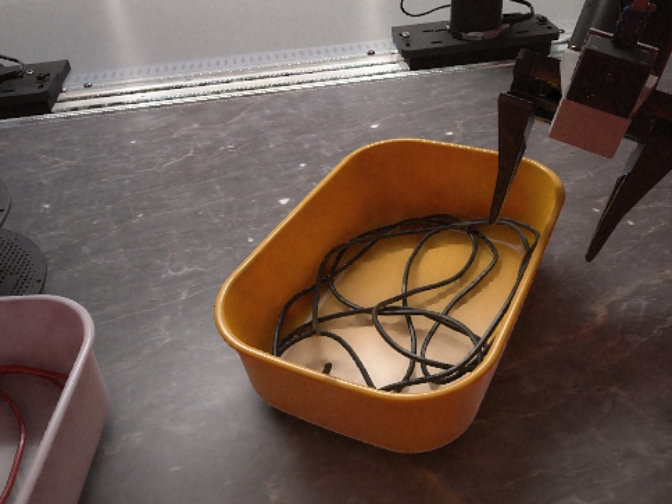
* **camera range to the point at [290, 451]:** 345 mm
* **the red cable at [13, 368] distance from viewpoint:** 383 mm
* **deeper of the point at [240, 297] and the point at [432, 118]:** the point at [432, 118]
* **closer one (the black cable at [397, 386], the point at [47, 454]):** the point at [47, 454]
